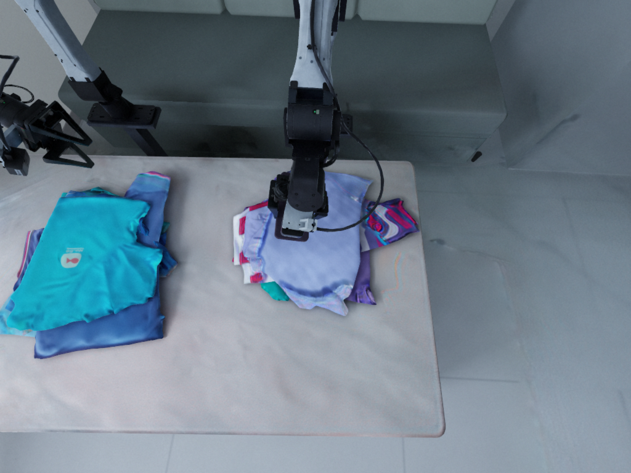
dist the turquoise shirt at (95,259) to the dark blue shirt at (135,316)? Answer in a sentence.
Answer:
My estimate is 175 millimetres.
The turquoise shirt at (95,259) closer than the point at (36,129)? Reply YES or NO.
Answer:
NO.
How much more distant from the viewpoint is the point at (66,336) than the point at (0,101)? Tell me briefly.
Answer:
129 millimetres, approximately.
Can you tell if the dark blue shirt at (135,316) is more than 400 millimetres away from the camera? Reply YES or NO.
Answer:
YES.
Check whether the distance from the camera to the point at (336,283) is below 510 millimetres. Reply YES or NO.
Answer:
NO.
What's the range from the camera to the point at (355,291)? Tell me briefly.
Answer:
Roughly 668 millimetres.
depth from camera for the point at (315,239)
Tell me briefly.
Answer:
Close to 692 millimetres.
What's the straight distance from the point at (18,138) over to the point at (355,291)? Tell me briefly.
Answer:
Roughly 752 millimetres.
